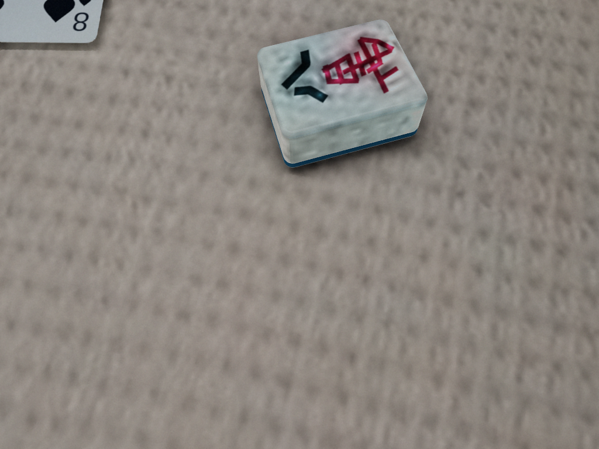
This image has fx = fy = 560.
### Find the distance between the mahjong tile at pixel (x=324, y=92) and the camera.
16 centimetres

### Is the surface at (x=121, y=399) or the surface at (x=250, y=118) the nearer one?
the surface at (x=121, y=399)

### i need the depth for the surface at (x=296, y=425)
15 centimetres

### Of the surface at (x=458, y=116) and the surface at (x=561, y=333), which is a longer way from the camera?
the surface at (x=458, y=116)

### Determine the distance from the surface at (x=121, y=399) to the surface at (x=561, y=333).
12 centimetres

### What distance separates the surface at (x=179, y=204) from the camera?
17 centimetres

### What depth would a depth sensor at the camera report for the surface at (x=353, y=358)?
15 centimetres

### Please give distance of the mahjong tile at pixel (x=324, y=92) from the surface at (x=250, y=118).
3 centimetres

